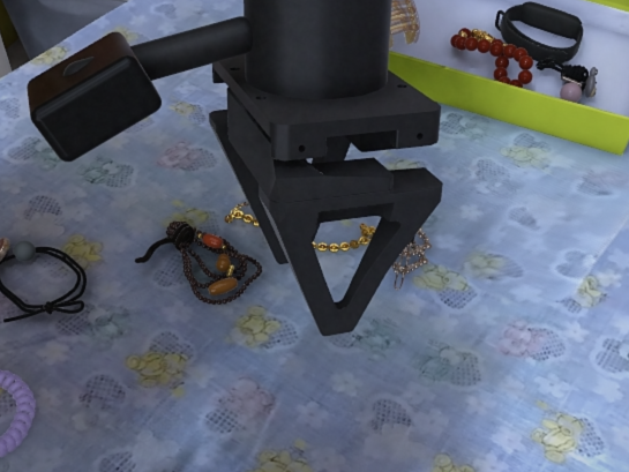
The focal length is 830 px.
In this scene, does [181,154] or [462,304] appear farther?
[181,154]

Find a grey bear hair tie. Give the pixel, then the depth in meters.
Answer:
(574,82), 0.617 meters

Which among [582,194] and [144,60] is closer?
[144,60]

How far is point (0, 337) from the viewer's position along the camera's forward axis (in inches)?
18.12

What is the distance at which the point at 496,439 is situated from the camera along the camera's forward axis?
0.434 metres

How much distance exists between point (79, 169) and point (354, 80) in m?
0.296

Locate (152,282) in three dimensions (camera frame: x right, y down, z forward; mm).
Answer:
(-95, 27, 492)

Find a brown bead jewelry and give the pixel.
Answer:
[186, 233]

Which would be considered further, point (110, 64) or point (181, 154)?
point (181, 154)

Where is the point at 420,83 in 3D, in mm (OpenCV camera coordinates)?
(78, -112, 612)

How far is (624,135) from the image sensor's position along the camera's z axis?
1.891 feet

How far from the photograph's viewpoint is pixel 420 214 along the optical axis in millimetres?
316

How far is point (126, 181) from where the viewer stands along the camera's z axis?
546 millimetres

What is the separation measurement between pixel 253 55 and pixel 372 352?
0.687 feet

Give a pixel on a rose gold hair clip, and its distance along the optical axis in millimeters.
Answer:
(420, 248), 517 millimeters

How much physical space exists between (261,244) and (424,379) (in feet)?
0.437

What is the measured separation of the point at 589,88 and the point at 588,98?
0.054 feet

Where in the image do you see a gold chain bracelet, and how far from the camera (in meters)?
(368, 232), 0.523 meters

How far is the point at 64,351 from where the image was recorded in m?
0.456

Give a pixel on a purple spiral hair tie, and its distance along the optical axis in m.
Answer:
(7, 446), 0.414 m

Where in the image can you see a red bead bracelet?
(500, 75)

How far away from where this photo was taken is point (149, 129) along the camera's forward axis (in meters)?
0.581

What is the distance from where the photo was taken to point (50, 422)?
427 millimetres
